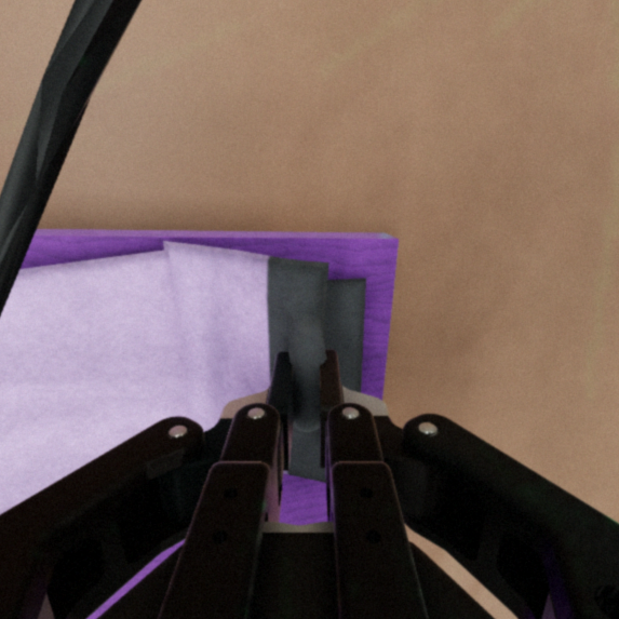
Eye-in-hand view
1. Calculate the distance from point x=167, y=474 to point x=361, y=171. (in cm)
Roughly 22.7 cm in a straight line.
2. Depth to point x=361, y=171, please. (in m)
I'd estimate 0.268 m.
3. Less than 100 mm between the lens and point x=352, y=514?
yep
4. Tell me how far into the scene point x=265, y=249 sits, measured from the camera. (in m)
The camera is 0.192 m from point x=265, y=249.
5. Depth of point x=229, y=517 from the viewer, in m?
Maybe 0.070 m.
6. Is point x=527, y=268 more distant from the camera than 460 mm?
nope
